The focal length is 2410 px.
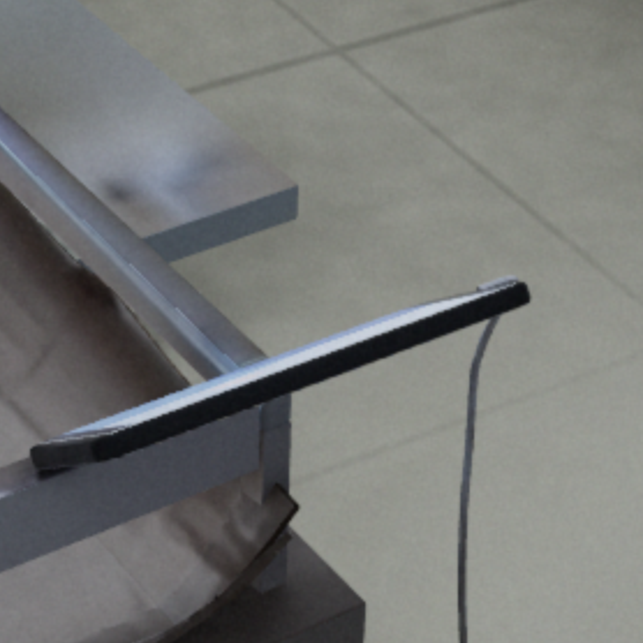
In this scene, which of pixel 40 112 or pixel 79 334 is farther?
pixel 40 112

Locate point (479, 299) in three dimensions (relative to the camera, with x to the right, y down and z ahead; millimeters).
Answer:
(53, -7, 805)

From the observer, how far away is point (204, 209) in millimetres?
1168

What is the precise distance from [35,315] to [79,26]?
0.347 m

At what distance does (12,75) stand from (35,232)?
25.9 centimetres

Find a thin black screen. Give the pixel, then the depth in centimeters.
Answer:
[253, 380], 77.0 centimeters

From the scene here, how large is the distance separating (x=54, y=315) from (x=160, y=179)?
0.208 m

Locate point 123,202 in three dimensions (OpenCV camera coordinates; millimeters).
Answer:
(-96, -58, 1171)

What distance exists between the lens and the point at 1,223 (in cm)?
104.3

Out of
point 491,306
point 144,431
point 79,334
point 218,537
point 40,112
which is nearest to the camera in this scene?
point 144,431

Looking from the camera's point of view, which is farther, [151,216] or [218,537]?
[151,216]

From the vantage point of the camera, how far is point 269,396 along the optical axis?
0.769 m

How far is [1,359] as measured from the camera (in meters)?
1.000

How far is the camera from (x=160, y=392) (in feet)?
3.092

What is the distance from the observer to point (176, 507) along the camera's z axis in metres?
0.913

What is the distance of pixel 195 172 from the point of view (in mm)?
1195

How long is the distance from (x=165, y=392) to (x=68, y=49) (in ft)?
1.298

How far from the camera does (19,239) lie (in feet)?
3.378
